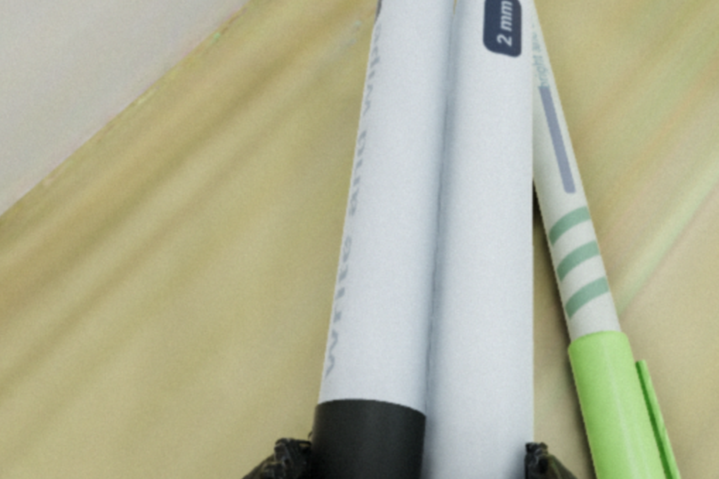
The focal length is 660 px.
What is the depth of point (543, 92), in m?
0.157
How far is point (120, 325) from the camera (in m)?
0.151
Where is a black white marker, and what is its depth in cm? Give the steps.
Position in the image: (421, 21)
Edges: (354, 159), (441, 168)
Size in the image = √((441 - 354)² + (168 - 159)²) = 87 px
Actual size ≈ 1.6 cm
Distance = focal length · actual size / size in the image = 660 · 1.6 / 87 = 12.1 cm
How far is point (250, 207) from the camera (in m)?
0.161
